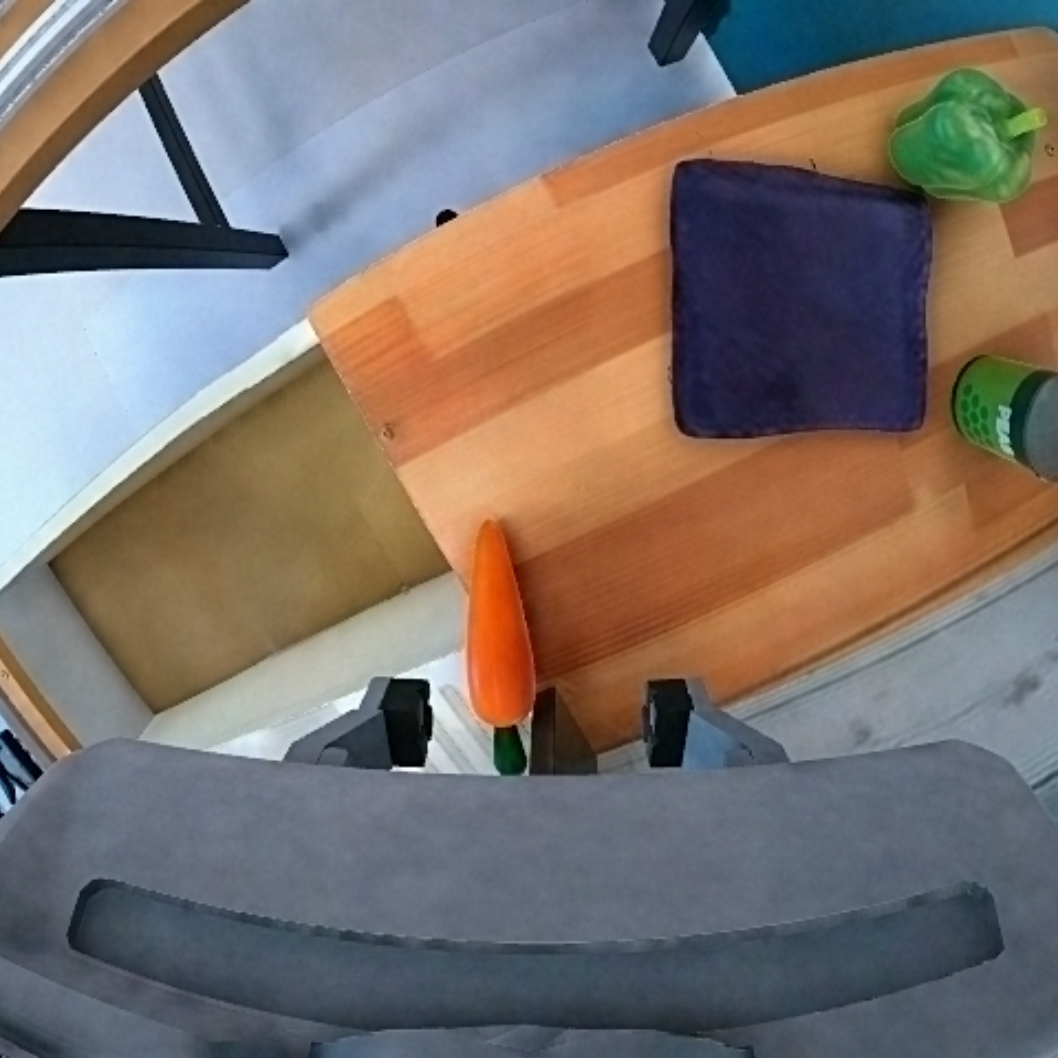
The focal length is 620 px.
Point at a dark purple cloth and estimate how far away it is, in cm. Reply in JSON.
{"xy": [810, 353], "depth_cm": 21.5}
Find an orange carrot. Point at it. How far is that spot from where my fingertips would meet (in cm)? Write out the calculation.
Where the fingertips would meet: at (537, 699), depth ≈ 15.8 cm
Orange carrot: at (490, 682), depth ≈ 24.6 cm
Forward = object depth − fingertip depth = 24.6 − 15.8 = 8.8 cm
Right of the fingertips ≈ -2.0 cm
Down from the fingertips ≈ 1.8 cm
Straight-line distance = √(forward² + right² + down²) = √(8.8² + (-2.0)² + 1.8²) = 9.2 cm
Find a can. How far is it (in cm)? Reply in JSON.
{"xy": [992, 395], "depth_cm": 19.6}
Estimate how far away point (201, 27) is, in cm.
17.9
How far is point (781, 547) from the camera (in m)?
0.253
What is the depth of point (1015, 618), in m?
0.228
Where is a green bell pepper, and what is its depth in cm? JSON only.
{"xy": [975, 131], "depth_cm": 13.6}
